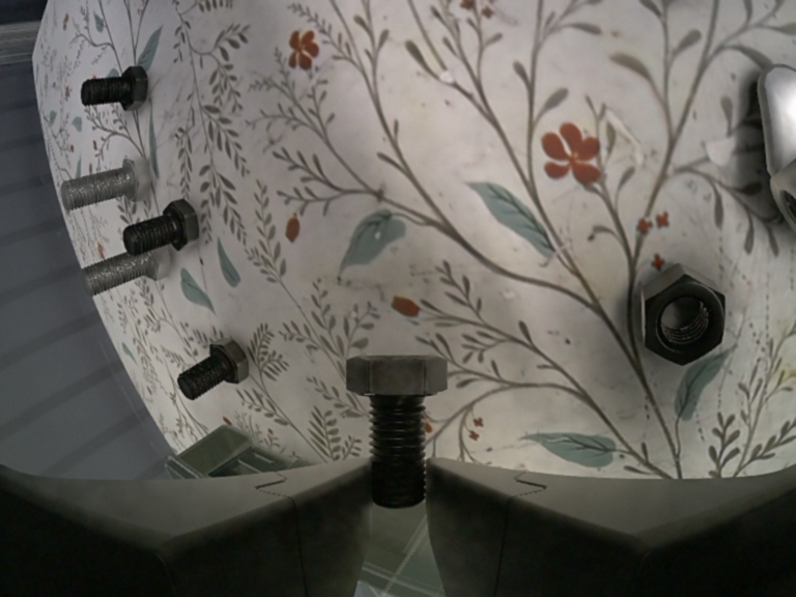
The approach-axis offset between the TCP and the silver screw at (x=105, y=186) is 0.071 m.
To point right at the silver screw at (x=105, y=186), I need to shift 0.149 m to the left and 0.095 m up.
